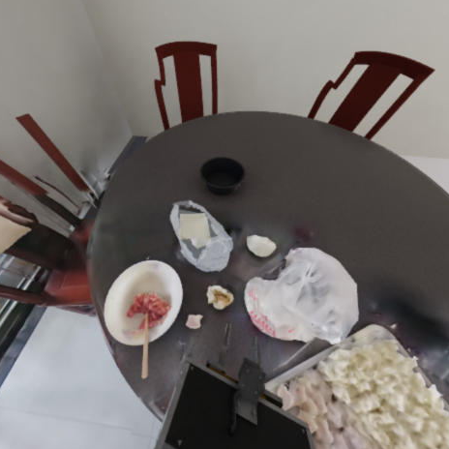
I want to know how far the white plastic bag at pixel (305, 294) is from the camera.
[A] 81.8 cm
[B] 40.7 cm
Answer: [B] 40.7 cm
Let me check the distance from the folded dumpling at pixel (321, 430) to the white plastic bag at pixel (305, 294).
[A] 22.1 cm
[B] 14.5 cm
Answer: [A] 22.1 cm
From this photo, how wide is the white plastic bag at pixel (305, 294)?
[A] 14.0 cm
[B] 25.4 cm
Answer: [B] 25.4 cm
